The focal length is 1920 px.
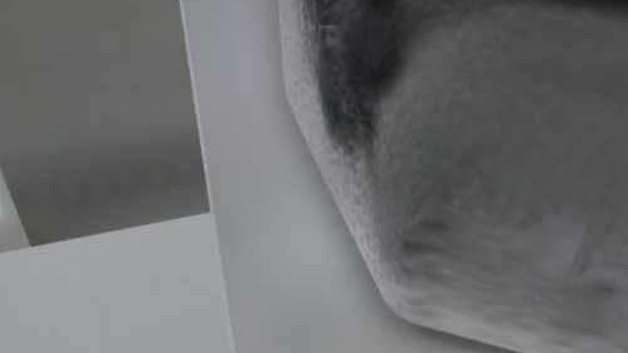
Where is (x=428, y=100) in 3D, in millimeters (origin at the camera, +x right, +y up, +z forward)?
(20, 13, 332)

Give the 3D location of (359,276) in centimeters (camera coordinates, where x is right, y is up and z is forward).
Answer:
(0.8, -1.8, 35.1)

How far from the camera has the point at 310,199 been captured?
1.192ft

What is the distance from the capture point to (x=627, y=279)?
31.6 cm

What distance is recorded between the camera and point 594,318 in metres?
0.322

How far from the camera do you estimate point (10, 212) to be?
2.040 metres

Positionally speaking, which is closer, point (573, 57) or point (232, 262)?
point (573, 57)

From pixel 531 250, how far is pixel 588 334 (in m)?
0.018

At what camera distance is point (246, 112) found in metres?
0.379

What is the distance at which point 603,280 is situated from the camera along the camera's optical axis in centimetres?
31.8

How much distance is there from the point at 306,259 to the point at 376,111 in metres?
0.033

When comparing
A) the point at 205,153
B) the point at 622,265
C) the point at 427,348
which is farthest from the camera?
the point at 205,153

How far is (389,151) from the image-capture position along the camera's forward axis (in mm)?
335

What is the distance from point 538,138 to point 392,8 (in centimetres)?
4.1

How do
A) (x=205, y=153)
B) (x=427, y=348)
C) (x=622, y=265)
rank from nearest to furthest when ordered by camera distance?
(x=622, y=265) < (x=427, y=348) < (x=205, y=153)

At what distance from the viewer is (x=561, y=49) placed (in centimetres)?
32.8

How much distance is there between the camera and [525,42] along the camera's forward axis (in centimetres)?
33.0

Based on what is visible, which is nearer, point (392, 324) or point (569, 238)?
point (569, 238)

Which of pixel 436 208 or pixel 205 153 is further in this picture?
pixel 205 153

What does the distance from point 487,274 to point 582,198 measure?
22 mm

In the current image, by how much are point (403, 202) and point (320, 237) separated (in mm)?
31

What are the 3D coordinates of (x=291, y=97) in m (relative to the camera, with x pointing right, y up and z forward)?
(-0.004, 0.015, 0.373)

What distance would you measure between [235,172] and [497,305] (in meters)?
0.066
